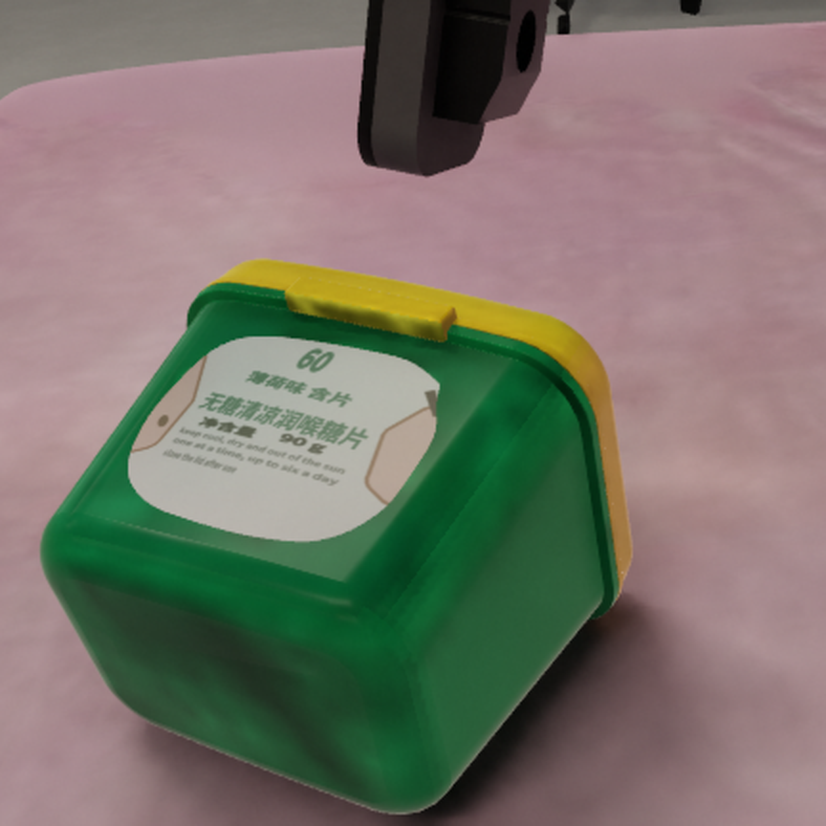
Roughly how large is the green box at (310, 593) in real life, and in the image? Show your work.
True size ≈ 8.8 cm
Edge pixels: (210, 747), (481, 332)
Apparent size = √((481 − 210)² + (747 − 332)²) = 496 px
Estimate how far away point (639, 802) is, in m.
0.228
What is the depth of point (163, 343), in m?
0.386
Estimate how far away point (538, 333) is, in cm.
22.9
